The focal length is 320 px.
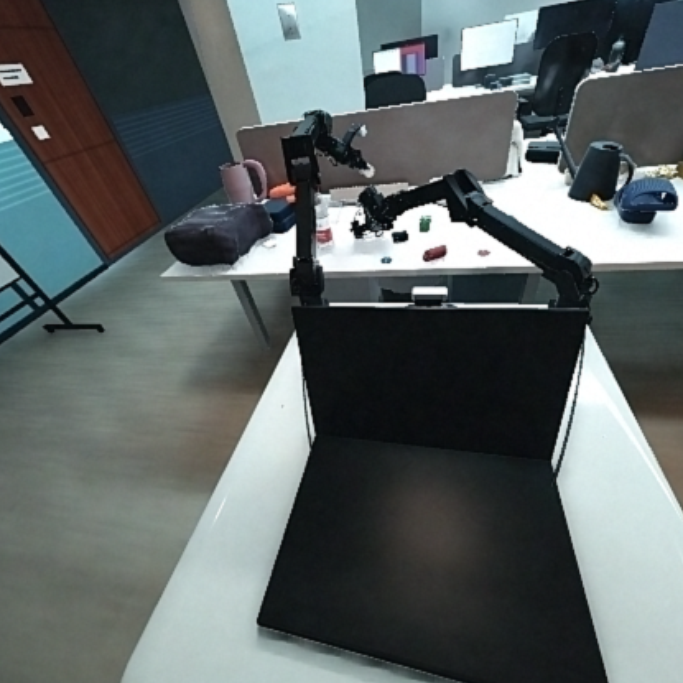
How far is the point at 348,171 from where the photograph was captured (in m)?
1.457

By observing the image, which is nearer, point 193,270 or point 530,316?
point 530,316

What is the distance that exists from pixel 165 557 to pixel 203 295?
181.5 centimetres

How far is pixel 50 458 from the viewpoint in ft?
5.413

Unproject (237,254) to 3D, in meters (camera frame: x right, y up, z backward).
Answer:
(-0.369, 0.322, -1.156)

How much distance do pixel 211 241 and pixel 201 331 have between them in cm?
125.1

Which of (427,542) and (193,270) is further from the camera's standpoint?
(193,270)

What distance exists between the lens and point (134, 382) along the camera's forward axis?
194.8 centimetres

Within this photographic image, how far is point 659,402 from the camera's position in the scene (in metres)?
1.298

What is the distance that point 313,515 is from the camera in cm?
49.1

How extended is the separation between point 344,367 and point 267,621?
32.4 cm

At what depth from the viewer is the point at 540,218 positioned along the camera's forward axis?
1.076 m

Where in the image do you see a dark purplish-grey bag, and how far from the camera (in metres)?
(211, 229), 1.085 metres

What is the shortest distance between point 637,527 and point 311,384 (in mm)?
485

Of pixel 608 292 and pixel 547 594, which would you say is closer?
pixel 547 594

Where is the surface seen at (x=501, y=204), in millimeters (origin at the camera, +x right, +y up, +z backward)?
(627, 541, -1203)

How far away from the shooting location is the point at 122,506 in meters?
1.403

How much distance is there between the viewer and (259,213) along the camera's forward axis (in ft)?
4.028

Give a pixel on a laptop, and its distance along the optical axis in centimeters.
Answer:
(397,565), 42.9 centimeters
